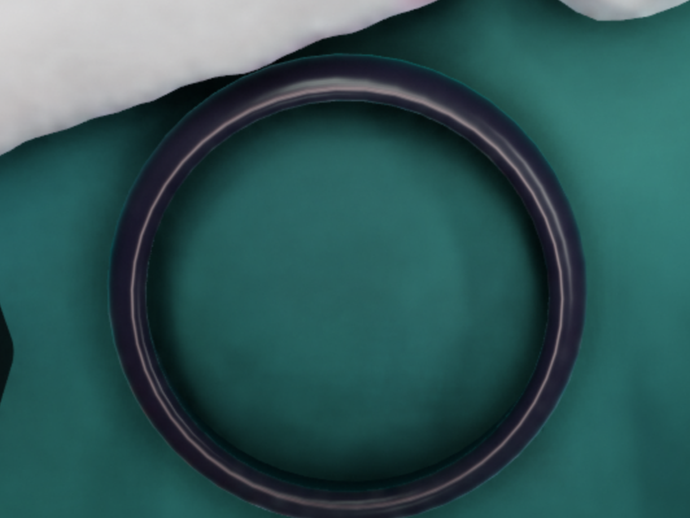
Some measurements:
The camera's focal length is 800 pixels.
How far off is the point at column 313, row 161 from the dark ring at column 383, row 81?
(A) 23 mm (B) 46 mm (C) 6 mm (D) 12 mm
(A)
Nearer to camera: the dark ring at column 383, row 81, or the point at column 236, row 407?
(A) the point at column 236, row 407 (B) the dark ring at column 383, row 81
(B)
What distance separates the point at column 236, row 407 from the point at column 497, row 287?
(A) 52 mm (B) 101 mm
(A)
From this vantage point, how far off is the point at column 497, row 287?
(A) 298 mm (B) 431 mm (C) 206 mm (D) 142 mm
(D)
Taking depth into account, what's the distance between the point at column 201, row 347 and the point at column 381, row 357?
(A) 15 mm (B) 22 mm (C) 10 mm (D) 33 mm
(D)
From where this photo was taken, how far away is the point at column 624, row 226?
(A) 285 mm (B) 139 mm
(B)
